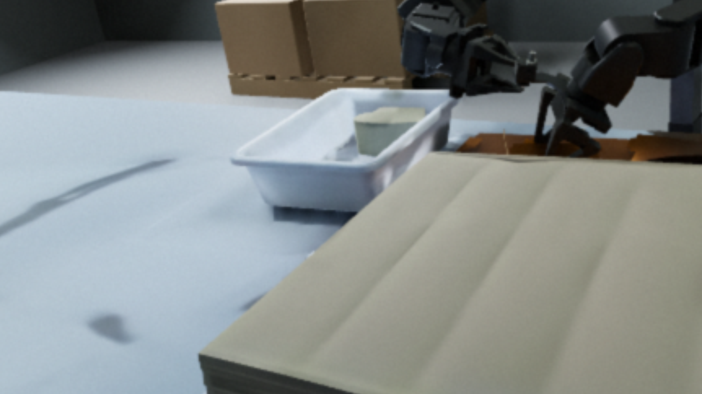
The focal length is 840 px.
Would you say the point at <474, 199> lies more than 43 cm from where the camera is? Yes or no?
yes
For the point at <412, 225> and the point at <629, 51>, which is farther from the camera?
the point at <629, 51>
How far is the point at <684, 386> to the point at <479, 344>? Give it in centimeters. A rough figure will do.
14 cm
